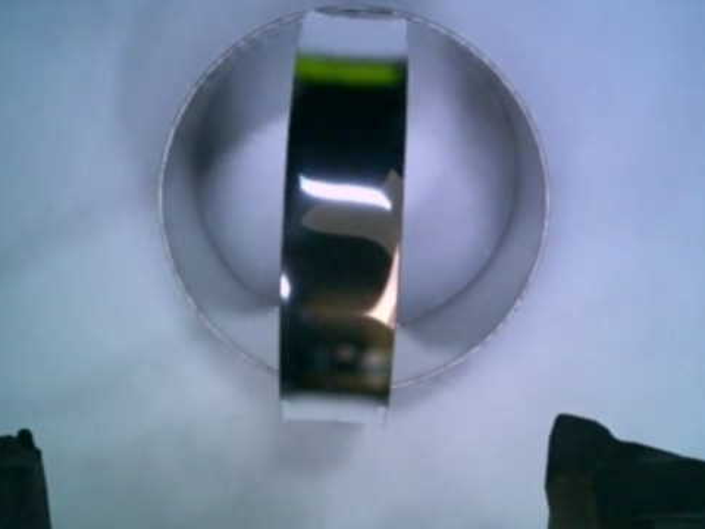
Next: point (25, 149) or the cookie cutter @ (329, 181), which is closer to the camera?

cookie cutter @ (329, 181)

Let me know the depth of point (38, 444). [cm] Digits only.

21.5

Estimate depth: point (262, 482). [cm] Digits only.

21.7

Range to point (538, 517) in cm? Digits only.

21.8

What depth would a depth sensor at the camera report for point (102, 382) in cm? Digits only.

21.2

